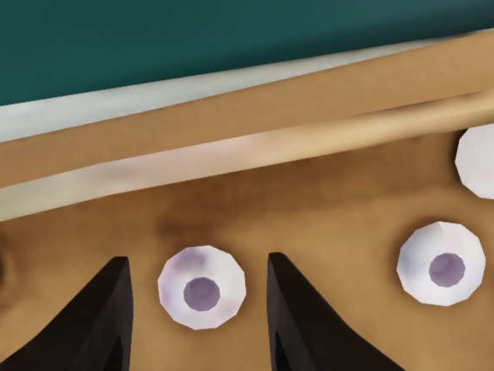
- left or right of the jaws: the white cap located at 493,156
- Right.
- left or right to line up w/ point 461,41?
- Right.
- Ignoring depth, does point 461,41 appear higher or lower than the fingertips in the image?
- Higher.
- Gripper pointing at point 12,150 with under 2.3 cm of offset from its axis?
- No.
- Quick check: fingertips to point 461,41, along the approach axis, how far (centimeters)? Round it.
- 3 cm.
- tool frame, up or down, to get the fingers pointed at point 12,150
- Up.
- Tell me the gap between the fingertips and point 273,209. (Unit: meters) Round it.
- 0.02 m.
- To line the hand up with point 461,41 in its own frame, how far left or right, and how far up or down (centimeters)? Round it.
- 6 cm to the right and 4 cm up.
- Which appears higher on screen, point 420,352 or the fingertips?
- The fingertips.
